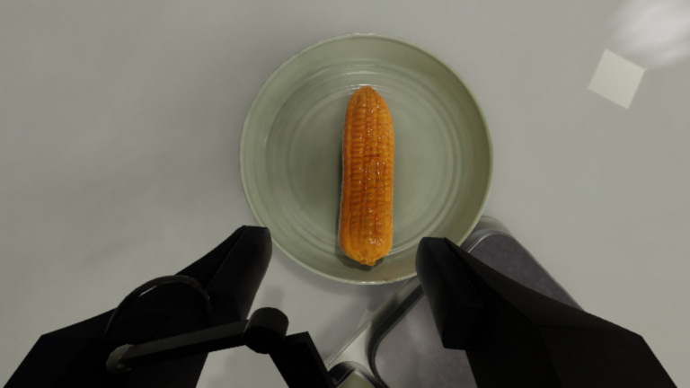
Say whether the corn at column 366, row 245 is left of the gripper. True or false?
Answer:
false
Sideways distance, fingertips to point column 370, row 67? Answer in a sentence.
Answer:
In the left-right direction, point column 370, row 67 is displaced from the claw by 20 mm to the right.
Tell me how far the end effector's fingertips are from point column 402, row 230. Answer in a sentence.
Answer:
The distance from the fingertips to point column 402, row 230 is 97 mm.
Say whether I should move up or down, in my camera's view, to point at point column 370, row 67. Answer in a sentence.
Answer:
As shown by the wrist cam, the gripper reaches point column 370, row 67 in aim by moving up.
The distance from the gripper fingertips to point column 466, row 222 is what? Answer in a sentence.
Answer:
Right now, point column 466, row 222 is 116 mm from the gripper tips.
Along the gripper's axis, how far is point column 370, row 67 ahead of the jaws? Answer in a sentence.
Answer:
Projected onto the approach axis, the distance from the fingertips to point column 370, row 67 comes to 134 mm.
How far forward of the tool tip is the corn, along the tool axis? Answer in a sentence.
Answer:
The approach depth from the fingertips to the corn is about 37 mm.
